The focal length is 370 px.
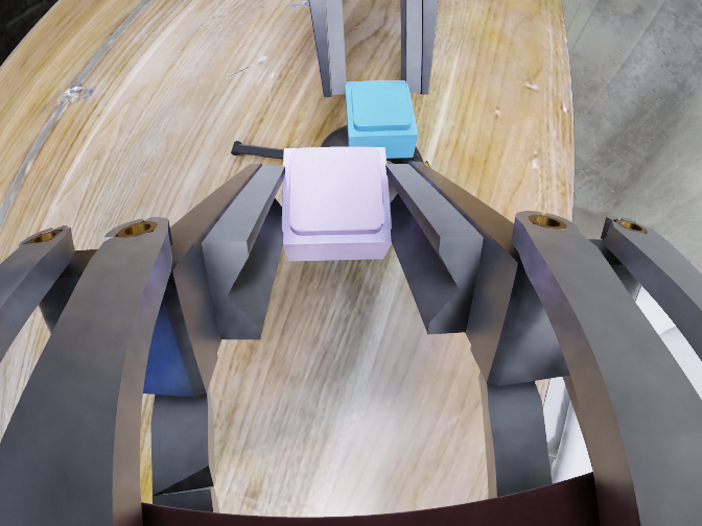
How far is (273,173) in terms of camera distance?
10.0 cm

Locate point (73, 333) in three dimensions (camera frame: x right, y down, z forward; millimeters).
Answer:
(-23, 6, 24)

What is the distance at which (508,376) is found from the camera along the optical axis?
0.055 m

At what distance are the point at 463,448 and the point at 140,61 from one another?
41.9cm

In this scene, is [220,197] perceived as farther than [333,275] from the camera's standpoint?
No

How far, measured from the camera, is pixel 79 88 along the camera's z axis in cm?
27.7

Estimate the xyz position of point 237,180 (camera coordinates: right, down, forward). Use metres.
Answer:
(-0.029, -0.021, 0.091)

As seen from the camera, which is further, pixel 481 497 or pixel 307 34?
pixel 307 34

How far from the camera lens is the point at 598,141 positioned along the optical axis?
2.868ft

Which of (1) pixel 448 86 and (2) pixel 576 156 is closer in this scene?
(1) pixel 448 86

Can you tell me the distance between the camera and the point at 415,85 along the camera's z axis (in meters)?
0.173

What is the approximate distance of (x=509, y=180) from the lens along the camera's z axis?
9.39 inches

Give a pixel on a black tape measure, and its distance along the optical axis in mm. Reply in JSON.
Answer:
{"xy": [270, 153], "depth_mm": 236}

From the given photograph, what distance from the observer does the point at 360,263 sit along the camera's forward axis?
221mm

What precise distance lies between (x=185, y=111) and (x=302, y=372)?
220mm

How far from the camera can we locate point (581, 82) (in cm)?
73.0

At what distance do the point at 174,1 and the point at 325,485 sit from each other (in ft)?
1.589

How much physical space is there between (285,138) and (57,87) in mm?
297
